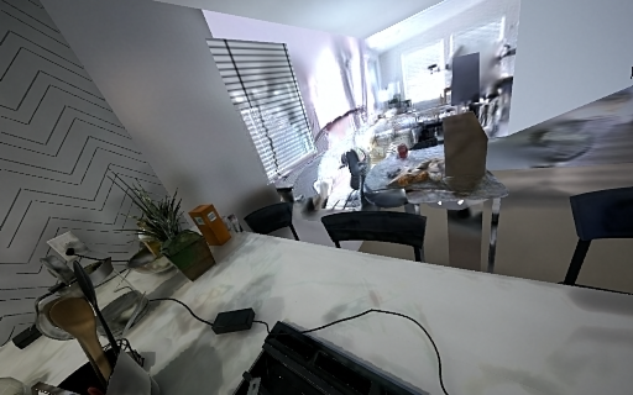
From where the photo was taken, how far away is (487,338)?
387mm

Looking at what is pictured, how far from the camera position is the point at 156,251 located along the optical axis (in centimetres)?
88.9

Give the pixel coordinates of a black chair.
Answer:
(371,230)

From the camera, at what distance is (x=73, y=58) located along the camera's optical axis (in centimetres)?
96.5

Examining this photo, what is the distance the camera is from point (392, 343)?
42.6 centimetres

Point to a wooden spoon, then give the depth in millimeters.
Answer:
(76, 321), 433 millimeters

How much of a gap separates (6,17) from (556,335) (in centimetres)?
204.3

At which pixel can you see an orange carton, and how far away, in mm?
(215, 236), 1000 mm

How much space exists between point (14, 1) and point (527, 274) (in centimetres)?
306.0

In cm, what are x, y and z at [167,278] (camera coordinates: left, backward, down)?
(68.1, -90.9, 37.0)

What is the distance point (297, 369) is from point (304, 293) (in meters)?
0.214

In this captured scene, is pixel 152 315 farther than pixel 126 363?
Yes

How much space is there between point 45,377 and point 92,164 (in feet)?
2.895

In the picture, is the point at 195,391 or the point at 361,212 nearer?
the point at 195,391

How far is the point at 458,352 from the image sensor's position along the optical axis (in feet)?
1.254

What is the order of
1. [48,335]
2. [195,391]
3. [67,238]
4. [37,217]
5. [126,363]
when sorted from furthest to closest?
[67,238]
[37,217]
[48,335]
[195,391]
[126,363]

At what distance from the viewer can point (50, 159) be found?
0.912 metres

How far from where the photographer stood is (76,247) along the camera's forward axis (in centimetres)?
97.0

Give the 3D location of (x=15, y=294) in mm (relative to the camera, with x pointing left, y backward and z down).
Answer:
(1278, -844, 412)

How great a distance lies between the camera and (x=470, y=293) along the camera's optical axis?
47.1 cm

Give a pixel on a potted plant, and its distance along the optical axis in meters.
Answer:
(194, 258), 0.815 meters

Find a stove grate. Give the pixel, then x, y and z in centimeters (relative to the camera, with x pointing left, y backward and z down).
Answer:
(277, 353), at (8.7, -44.4, 34.9)
